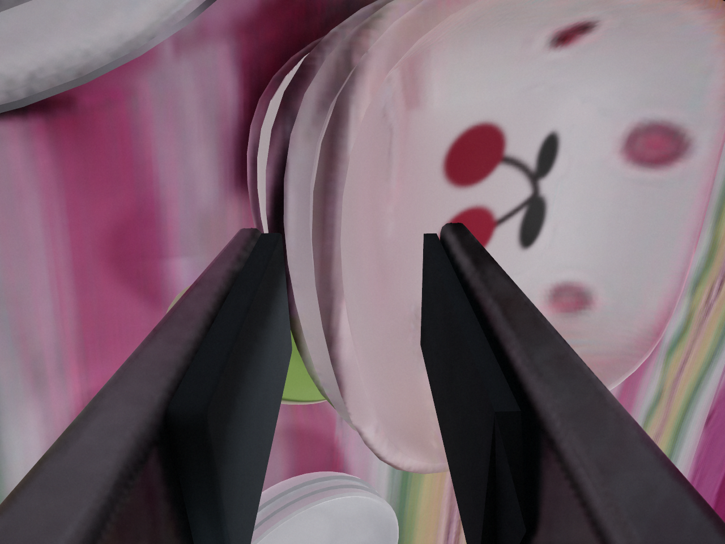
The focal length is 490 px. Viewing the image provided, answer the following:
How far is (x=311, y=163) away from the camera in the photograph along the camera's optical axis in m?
0.080

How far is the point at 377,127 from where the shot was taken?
0.100 m

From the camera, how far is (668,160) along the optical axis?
135 mm

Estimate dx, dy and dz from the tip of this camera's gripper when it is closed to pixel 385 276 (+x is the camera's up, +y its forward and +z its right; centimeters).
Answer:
(0.2, 4.0, 0.7)

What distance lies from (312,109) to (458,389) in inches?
1.92

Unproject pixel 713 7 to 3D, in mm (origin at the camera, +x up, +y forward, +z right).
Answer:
(57, 106, 76)

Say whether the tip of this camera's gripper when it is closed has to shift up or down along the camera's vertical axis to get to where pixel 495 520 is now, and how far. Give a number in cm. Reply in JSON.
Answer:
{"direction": "down", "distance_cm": 1.8}

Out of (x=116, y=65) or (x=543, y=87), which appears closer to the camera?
(x=116, y=65)

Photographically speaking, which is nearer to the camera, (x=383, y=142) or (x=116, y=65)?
(x=116, y=65)

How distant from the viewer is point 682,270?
0.141 meters

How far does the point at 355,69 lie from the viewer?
0.069 metres

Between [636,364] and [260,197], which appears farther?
[636,364]

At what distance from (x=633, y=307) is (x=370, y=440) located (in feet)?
0.328

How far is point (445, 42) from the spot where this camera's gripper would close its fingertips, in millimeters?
52

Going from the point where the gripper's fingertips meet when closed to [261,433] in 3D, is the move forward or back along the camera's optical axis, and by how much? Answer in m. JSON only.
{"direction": "back", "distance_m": 0.023}

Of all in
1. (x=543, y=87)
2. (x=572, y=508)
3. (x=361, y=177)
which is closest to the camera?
(x=572, y=508)

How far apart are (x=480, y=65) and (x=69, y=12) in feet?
0.257

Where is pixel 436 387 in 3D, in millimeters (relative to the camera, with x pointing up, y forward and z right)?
(-16, 67, 10)

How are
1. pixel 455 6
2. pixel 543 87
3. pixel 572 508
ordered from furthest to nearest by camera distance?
pixel 543 87 > pixel 455 6 > pixel 572 508

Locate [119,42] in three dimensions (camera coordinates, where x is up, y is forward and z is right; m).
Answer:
(0.034, 0.073, -0.036)

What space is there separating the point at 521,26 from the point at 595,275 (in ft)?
0.272

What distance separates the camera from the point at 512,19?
9.6cm

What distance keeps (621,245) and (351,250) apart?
0.093 meters

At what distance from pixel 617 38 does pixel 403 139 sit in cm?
5.8

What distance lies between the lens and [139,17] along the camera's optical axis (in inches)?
2.95

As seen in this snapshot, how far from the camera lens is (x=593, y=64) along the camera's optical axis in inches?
4.90

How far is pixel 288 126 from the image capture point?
0.084 metres
